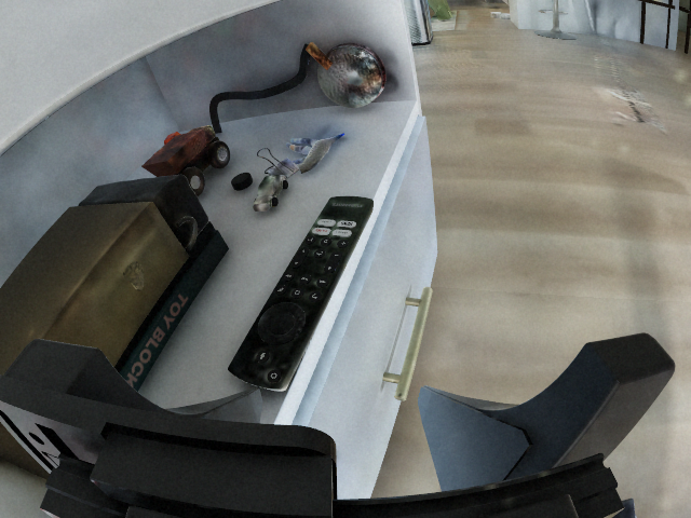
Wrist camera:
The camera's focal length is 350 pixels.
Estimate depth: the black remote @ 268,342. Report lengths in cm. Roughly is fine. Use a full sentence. From where the picture was taken, the black remote @ 268,342 is about 18 cm away.
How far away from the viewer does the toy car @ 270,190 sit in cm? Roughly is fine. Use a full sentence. The depth of the toy car @ 270,190 is 30 cm.
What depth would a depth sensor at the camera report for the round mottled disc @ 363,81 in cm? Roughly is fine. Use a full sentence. The camera's distance to the round mottled disc @ 363,81 comes out to 39 cm.
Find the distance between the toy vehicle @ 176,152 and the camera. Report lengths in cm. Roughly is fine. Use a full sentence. In camera coordinates, the toy vehicle @ 176,152 has a depth of 32 cm.
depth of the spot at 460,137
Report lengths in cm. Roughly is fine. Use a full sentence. From the lens, the spot at 460,137 is about 112 cm away.
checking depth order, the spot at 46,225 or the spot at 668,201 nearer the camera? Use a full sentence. The nearer to the camera, of the spot at 46,225 and the spot at 668,201, is the spot at 46,225.
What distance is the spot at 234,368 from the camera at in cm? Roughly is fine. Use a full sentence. The spot at 234,368 has a depth from the camera of 18 cm.
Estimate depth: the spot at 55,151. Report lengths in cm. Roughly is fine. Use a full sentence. The spot at 55,151 sits 36 cm from the camera.
